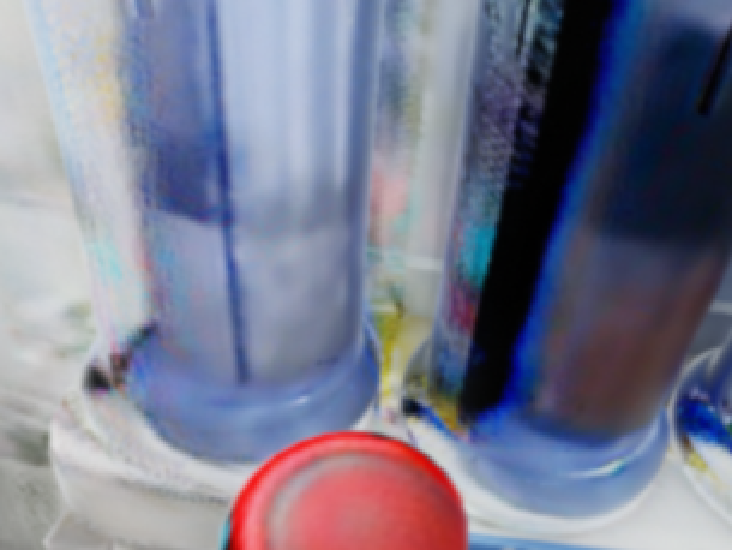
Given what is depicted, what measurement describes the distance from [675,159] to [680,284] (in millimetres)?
40

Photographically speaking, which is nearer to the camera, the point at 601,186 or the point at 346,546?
the point at 346,546

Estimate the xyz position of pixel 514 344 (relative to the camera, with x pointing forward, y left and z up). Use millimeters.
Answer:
(184, -45, -21)

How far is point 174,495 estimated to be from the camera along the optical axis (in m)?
0.229

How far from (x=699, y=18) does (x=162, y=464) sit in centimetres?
20.4

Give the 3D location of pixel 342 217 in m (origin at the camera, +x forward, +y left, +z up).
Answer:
(0.194, 0.006, 0.017)

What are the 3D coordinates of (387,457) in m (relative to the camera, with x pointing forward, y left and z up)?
(0.084, -0.003, -0.024)

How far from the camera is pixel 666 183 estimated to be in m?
0.141

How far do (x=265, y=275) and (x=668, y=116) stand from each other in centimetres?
11.5

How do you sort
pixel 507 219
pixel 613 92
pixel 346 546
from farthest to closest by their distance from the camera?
pixel 507 219
pixel 613 92
pixel 346 546

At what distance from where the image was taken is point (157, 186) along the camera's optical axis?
169 mm

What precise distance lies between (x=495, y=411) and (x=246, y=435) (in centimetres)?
8.5

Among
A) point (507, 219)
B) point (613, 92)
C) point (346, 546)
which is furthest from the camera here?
point (507, 219)

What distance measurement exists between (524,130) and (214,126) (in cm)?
7.5

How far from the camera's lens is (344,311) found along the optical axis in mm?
219

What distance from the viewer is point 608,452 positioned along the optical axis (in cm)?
20.4

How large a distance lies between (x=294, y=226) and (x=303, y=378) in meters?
0.061

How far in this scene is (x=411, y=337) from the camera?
29.7 cm

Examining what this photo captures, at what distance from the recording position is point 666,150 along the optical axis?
0.136m

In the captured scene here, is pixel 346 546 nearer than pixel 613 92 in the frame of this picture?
Yes

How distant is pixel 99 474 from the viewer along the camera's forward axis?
0.235 metres

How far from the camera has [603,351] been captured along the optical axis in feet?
0.568
